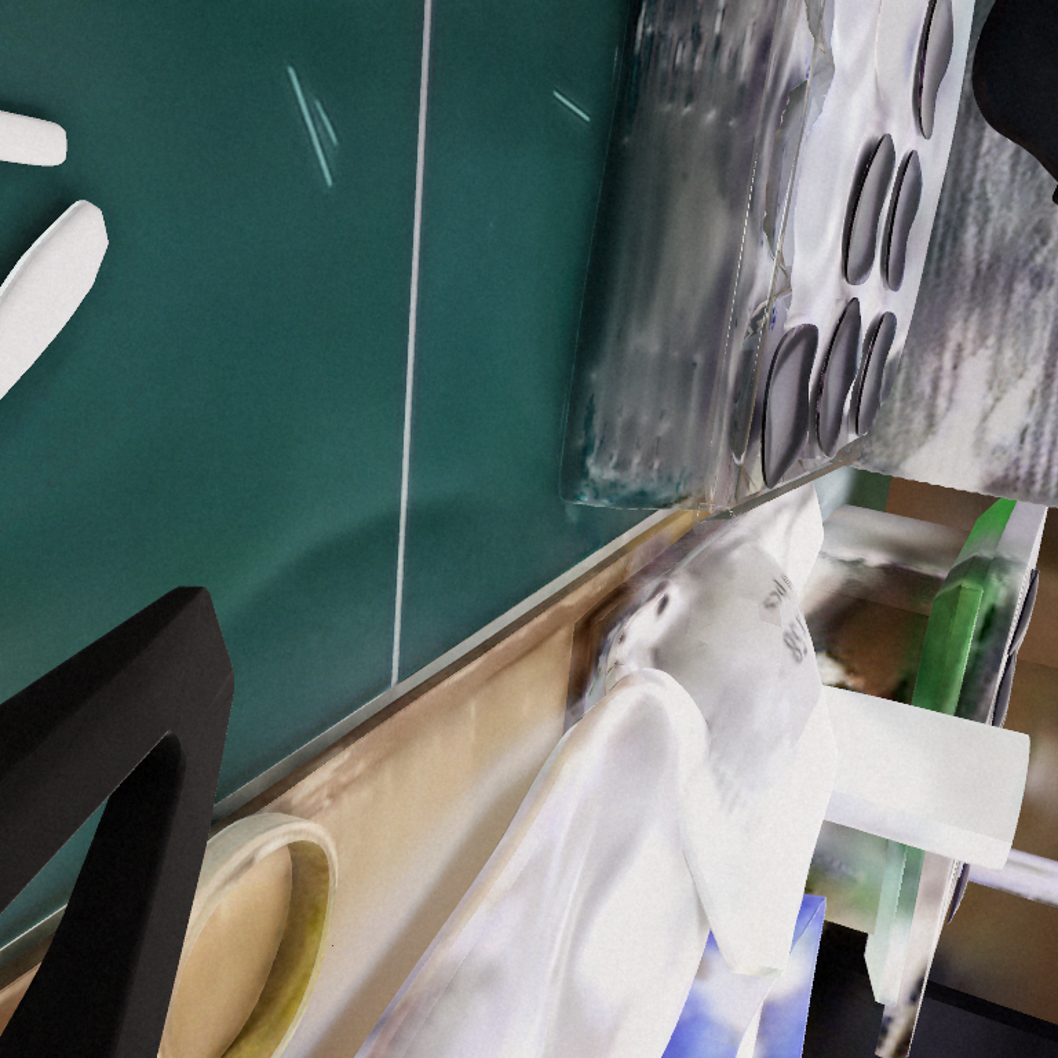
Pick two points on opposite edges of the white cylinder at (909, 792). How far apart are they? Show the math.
True size ~ 10.0 cm
Opposite edges: (898, 841), (930, 711)
Size in the image = sqrt((930 - 898)**2 + (841 - 711)**2) = 134 px
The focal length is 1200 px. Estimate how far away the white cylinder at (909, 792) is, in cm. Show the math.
Distance from the camera = focal length * true size / size in the image = 1200 * 10.0 / 134 = 89.6 cm
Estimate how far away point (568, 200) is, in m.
0.498
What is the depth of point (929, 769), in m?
0.867
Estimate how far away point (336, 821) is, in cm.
42.2
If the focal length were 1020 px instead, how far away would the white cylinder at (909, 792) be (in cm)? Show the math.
Distance from the camera = focal length * true size / size in the image = 1020 * 10.0 / 134 = 76.1 cm
